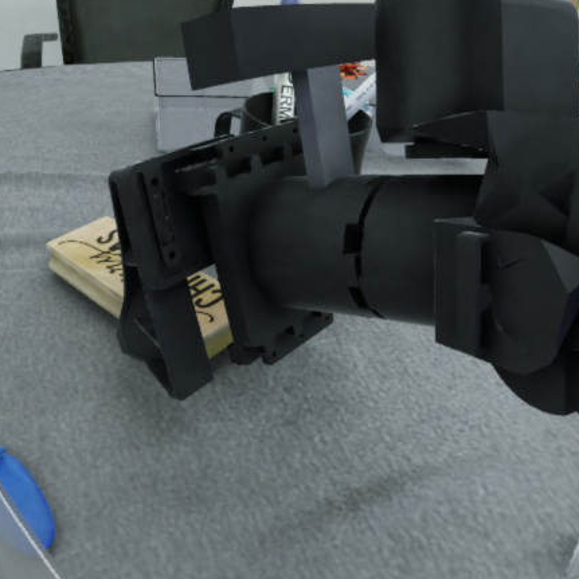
How far off is pixel <486, 519> from whoever took this picture? 27.5 cm, roughly.
Tell me how far into the scene pixel <247, 135> sits, measured from the camera. Looks like 25.6 cm.
Tell me: pixel <562, 75> or pixel <523, 281>, which is nearer the camera? Pixel <523, 281> is closest.
Which lies at the greater depth: pixel <19, 406> or pixel <372, 257>? Pixel <19, 406> lies farther out.
i need the depth for pixel <558, 266> Around 13.0 cm.
Not the pixel distance, the real one: how far is pixel <486, 519> from pixel <523, 281>? Roughly 17.8 cm.
